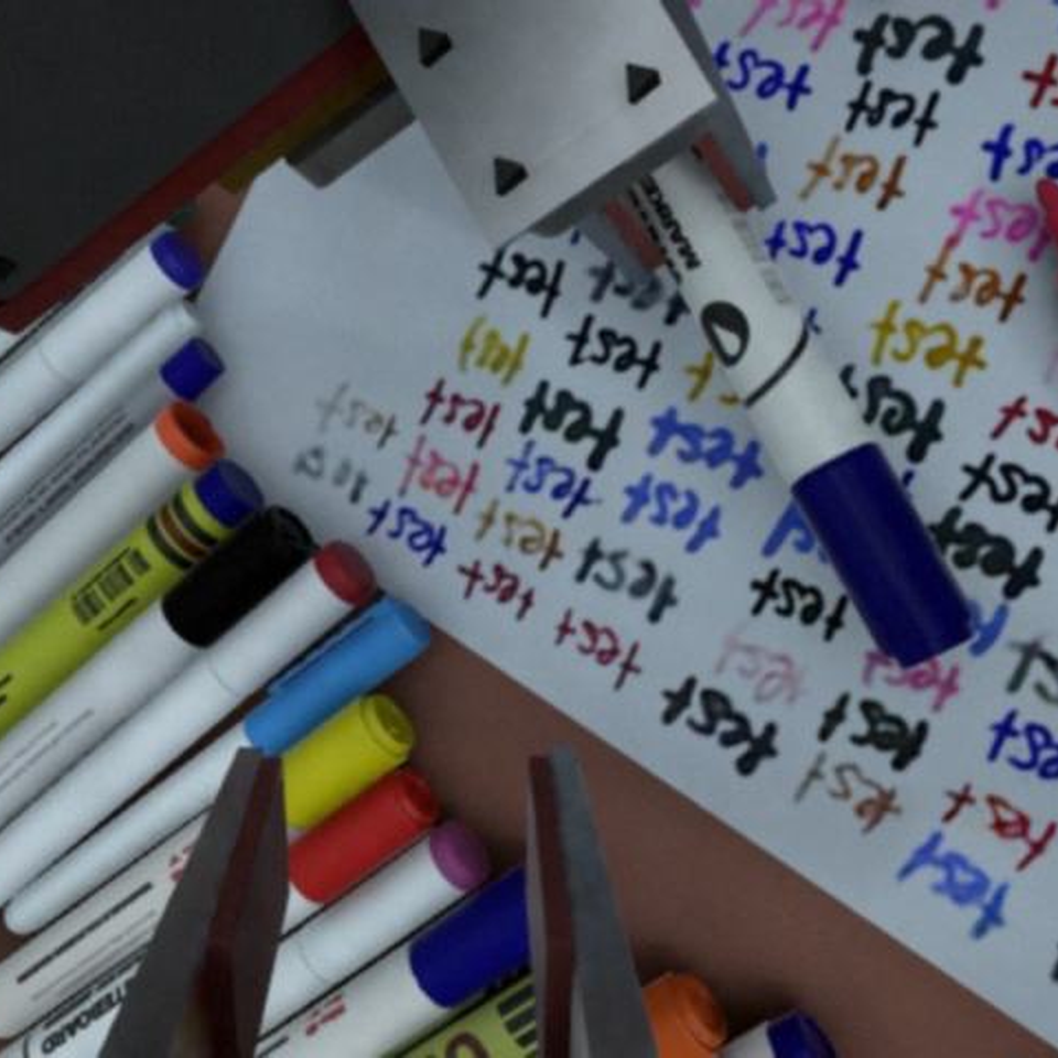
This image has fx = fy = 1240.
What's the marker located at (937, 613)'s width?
Roughly 16mm.
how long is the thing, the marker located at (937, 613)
Roughly 35mm.
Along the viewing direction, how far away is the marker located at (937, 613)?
Roughly 192mm.
